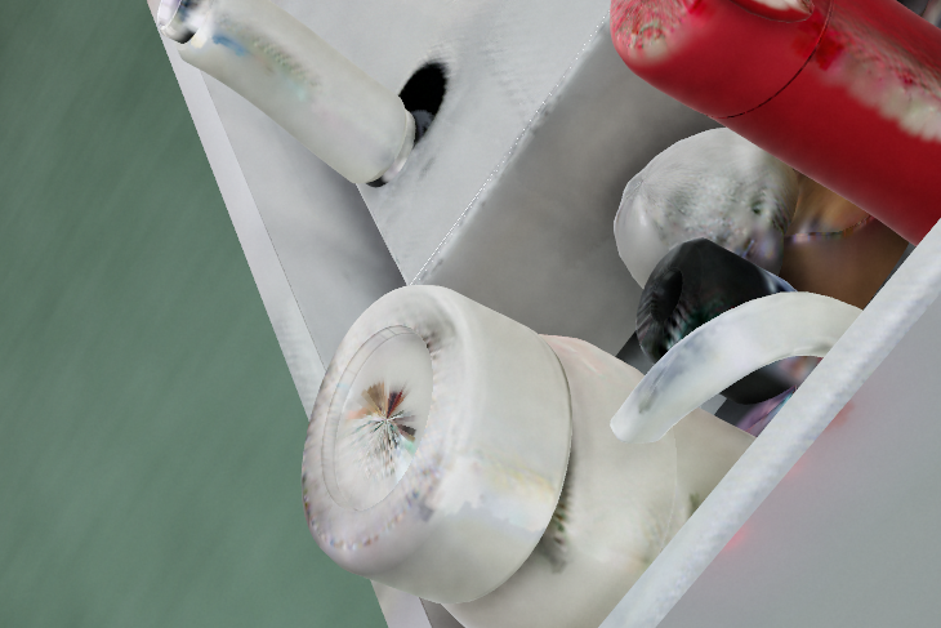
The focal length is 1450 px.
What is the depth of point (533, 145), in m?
0.566
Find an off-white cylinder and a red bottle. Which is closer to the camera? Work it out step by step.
Off-white cylinder: pixel (266, 74), depth ≈ 57.9 cm
Red bottle: pixel (935, 120), depth ≈ 45.7 cm
Compare the depths: 45.7 < 57.9
Answer: red bottle
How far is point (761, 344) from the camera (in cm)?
37.0
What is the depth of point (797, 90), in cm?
43.0
